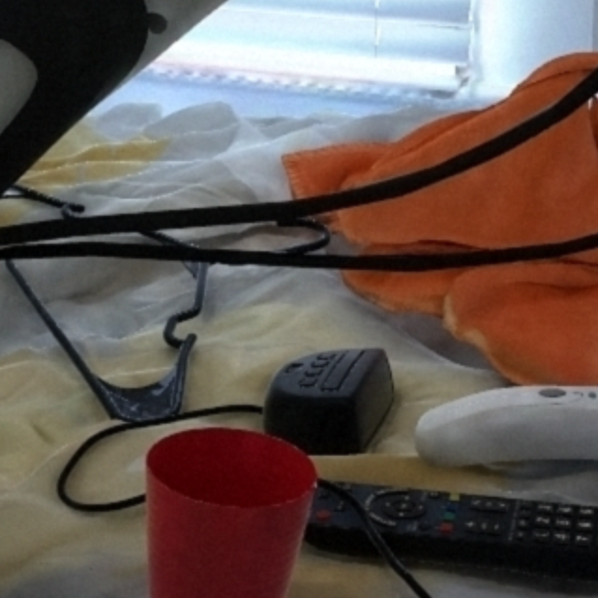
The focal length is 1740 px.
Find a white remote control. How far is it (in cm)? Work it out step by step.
Pixel: (488, 417)
Opposite edges: (541, 386), (542, 459)
Size in pixels = √((542 - 541)² + (459 - 386)²) = 73 px
Physical size ≈ 4.1 cm
Distance = focal length · physical size / size in pixels = 1740 · 4.1 / 73 = 97.7 cm
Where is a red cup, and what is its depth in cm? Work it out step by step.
Pixel: (209, 493)
Opposite edges: (146, 516), (309, 516)
Size in pixels = 309 - 146 = 163 px
Physical size ≈ 7.1 cm
Distance = focal length · physical size / size in pixels = 1740 · 7.1 / 163 = 75.8 cm
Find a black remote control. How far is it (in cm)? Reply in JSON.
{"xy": [587, 550], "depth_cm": 84.8}
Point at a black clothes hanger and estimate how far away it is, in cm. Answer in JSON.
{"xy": [167, 392], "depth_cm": 105.8}
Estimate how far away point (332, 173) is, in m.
1.352
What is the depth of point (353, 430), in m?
0.974
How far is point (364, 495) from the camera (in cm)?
89.5
